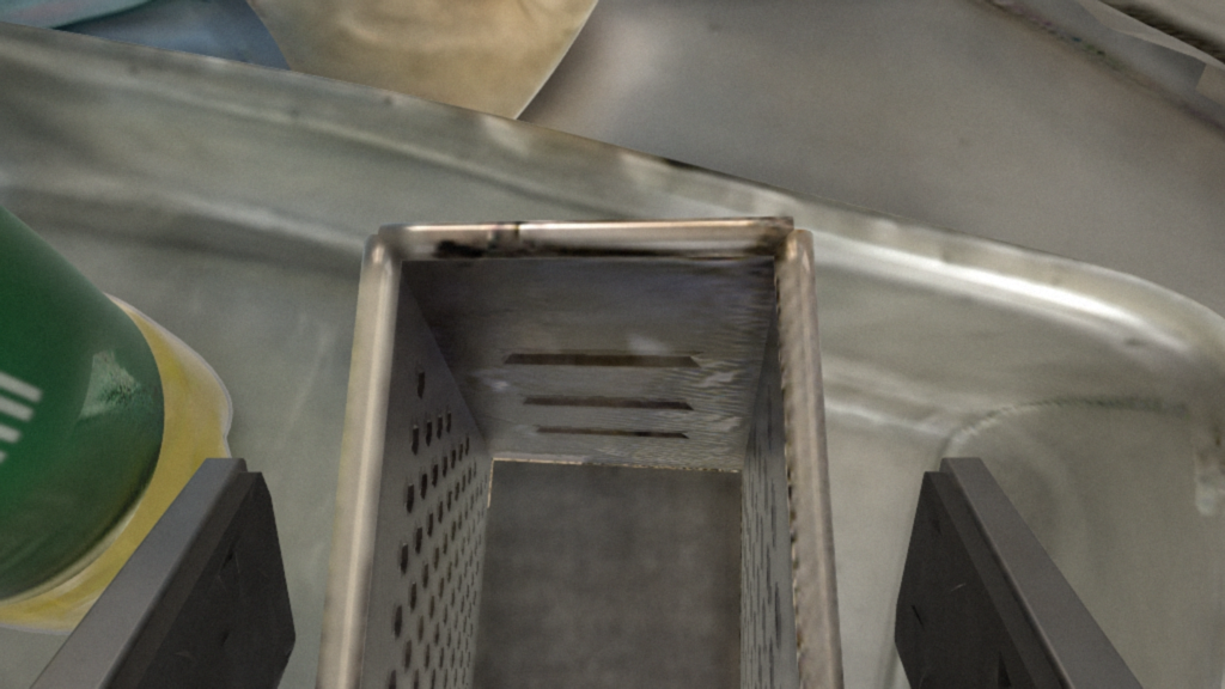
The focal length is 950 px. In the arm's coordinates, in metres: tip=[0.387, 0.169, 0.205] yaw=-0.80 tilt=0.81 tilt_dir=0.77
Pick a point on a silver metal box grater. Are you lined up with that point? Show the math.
Silver metal box grater: at (491, 359)
Where the gripper would land if lowered vertically: (607, 616)
Gap right in the image ≈ -0.014 m
Gap up in the image ≈ 0.027 m
Image right, in the arm's axes = (cos(yaw), sin(yaw)) = (cos(-0.80), sin(-0.80)) = (0.697, -0.717)
Image up, in the arm's axes = (-sin(yaw), cos(yaw)) = (0.717, 0.697)
Move = gap right × image right + gap up × image up = -0.014 × (0.697, -0.717) + 0.027 × (0.717, 0.697) = (0.010, 0.029) m
Goal = tip + move = (0.387, 0.169) + (0.010, 0.029) = (0.397, 0.198) m
Distance to move = √(0.010² + 0.029²) = 0.031 m
Lined up (within 0.02 m)? 0.031 ≥ 0.02, so no
